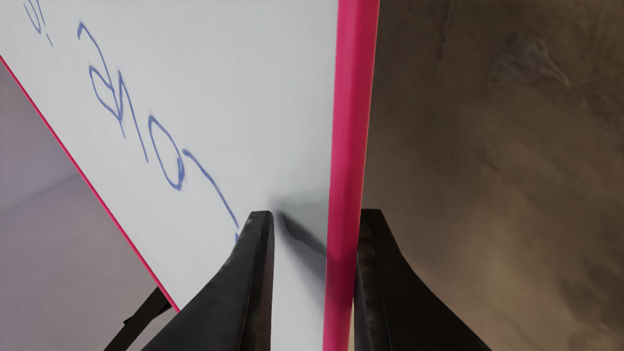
Does the gap between the lens and the black easel stand located at x=124, y=337 exceed 10 in?
[1] Yes [2] No
[1] Yes
Compute the depth of the surface at x=301, y=183 in camera coordinates.
[1] 1.3 in [2] 6.5 in [3] 3.8 in [4] 2.3 in
[2] 6.5 in
Estimate the camera's range to the surface at x=600, y=344.
[1] 9.1 in [2] 5.9 in [3] 14.0 in [4] 21.7 in
[1] 9.1 in
Tell me which of the surface at x=166, y=72 and the surface at x=86, y=3 is more distant from the lens.
[1] the surface at x=166, y=72 [2] the surface at x=86, y=3
[2] the surface at x=86, y=3
